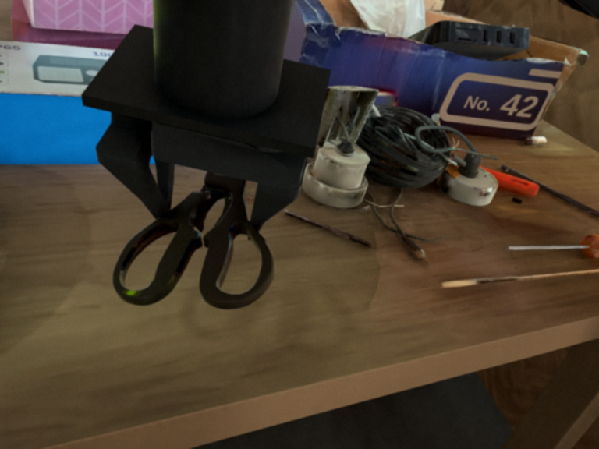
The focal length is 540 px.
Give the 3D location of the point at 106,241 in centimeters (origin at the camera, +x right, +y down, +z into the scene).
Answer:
(-12.9, 1.1, 36.1)

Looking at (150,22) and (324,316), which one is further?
(150,22)

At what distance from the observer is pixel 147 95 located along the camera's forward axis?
23.6cm

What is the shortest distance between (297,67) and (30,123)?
9.23 inches

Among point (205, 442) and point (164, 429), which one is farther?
point (205, 442)

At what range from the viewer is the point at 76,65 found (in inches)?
17.25

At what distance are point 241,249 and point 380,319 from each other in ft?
0.357

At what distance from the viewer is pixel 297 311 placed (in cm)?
34.5

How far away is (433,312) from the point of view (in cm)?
37.3

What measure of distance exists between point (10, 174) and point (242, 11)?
283mm

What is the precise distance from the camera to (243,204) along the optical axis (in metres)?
0.309

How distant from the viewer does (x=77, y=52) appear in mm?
460

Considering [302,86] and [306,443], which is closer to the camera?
[302,86]

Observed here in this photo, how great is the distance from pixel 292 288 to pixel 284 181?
0.129 meters

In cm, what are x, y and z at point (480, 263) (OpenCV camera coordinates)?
(14.8, 3.2, 43.9)

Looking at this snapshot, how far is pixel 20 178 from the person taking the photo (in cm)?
39.9

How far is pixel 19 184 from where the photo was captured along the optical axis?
39.3cm
